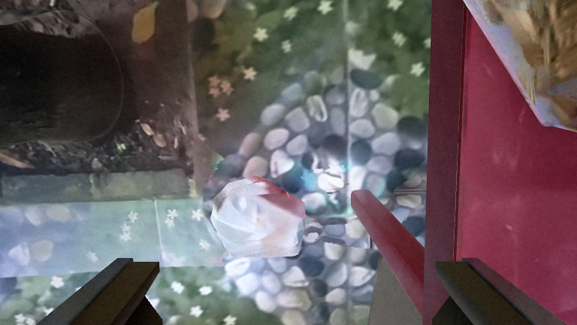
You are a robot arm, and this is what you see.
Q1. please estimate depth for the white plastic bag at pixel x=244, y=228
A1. The range from the camera to the white plastic bag at pixel x=244, y=228 is 63.1 centimeters.

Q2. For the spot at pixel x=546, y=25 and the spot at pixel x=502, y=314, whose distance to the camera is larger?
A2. Depth comparison of the spot at pixel x=546, y=25 and the spot at pixel x=502, y=314: the farther is the spot at pixel x=546, y=25.

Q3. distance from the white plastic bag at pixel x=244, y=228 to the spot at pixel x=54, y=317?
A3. As the crow flies, the white plastic bag at pixel x=244, y=228 to the spot at pixel x=54, y=317 is 55.6 centimeters.

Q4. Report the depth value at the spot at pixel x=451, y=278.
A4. From the viewpoint of this photo, the spot at pixel x=451, y=278 is 9.9 centimeters away.

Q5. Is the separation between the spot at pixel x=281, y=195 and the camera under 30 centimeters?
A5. no

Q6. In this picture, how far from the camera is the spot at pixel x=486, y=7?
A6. The distance between the camera and the spot at pixel x=486, y=7 comes out to 18.8 centimeters.

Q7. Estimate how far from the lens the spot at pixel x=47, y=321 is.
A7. From where the picture was taken, the spot at pixel x=47, y=321 is about 7.8 centimeters away.

